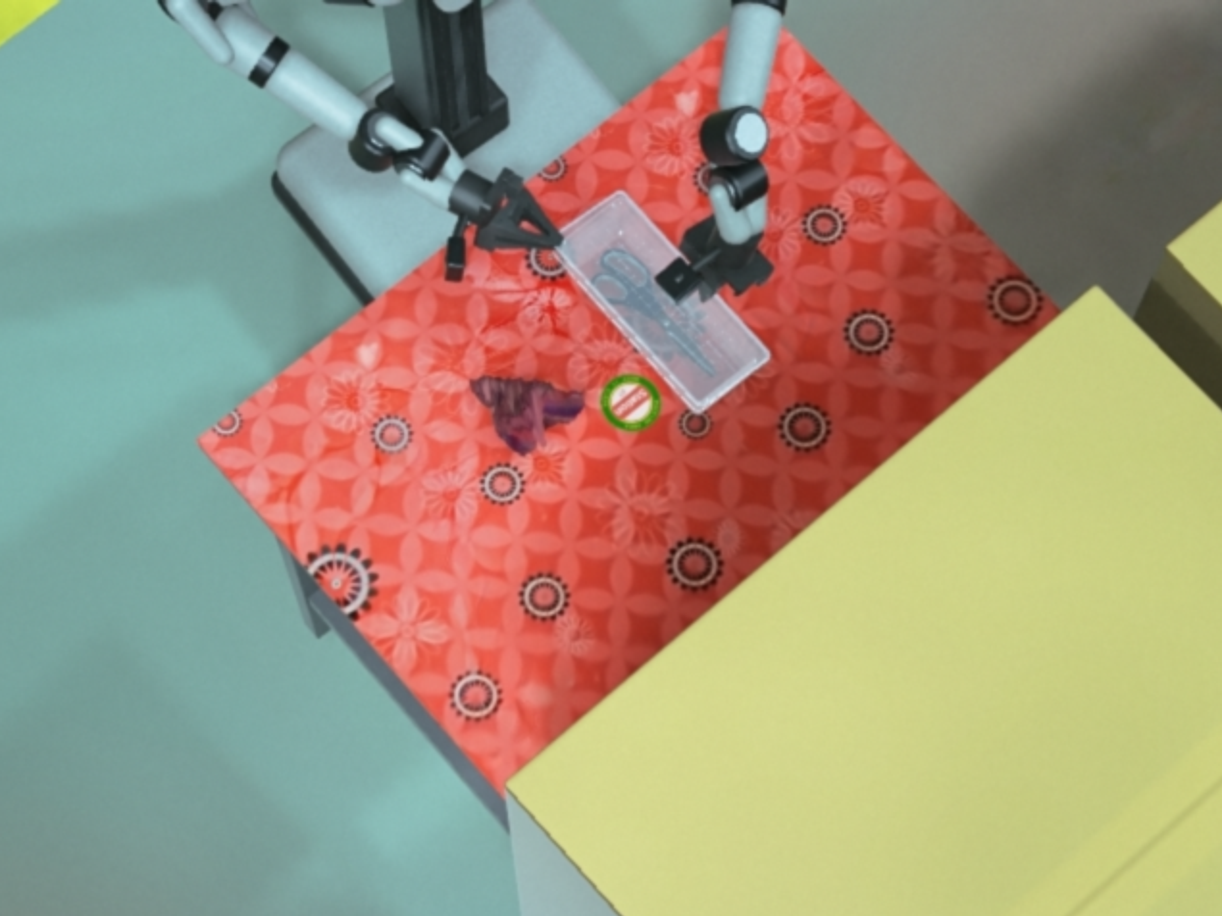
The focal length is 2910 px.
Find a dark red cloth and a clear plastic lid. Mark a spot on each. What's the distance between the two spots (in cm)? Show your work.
Dark red cloth: at (516, 416), depth ≈ 355.9 cm
Clear plastic lid: at (620, 258), depth ≈ 356.3 cm
Offset across the image ≈ 23.2 cm
Depth offset = 356.3 - 355.9 = 0.4 cm
Distance = √(offset across the image² + depth offset²) = √(23.2² + 0.4²) = 23.2 cm
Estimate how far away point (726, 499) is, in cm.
356.6
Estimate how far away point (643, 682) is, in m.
2.159
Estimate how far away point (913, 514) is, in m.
2.188
